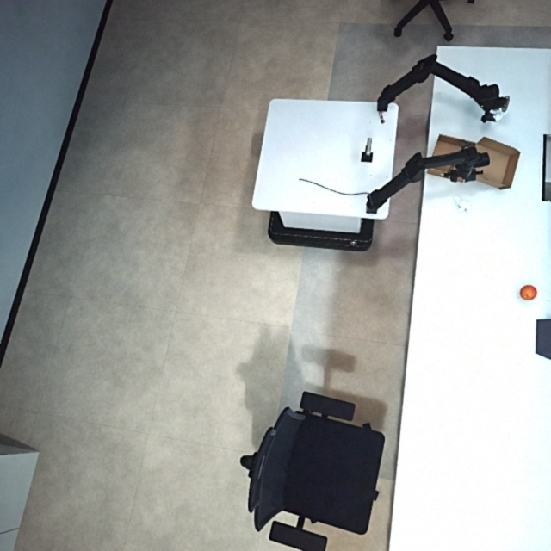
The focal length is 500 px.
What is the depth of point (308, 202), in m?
2.651
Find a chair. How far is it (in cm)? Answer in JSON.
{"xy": [290, 473], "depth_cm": 252.0}
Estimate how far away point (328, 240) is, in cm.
325.2
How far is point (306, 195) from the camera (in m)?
2.665
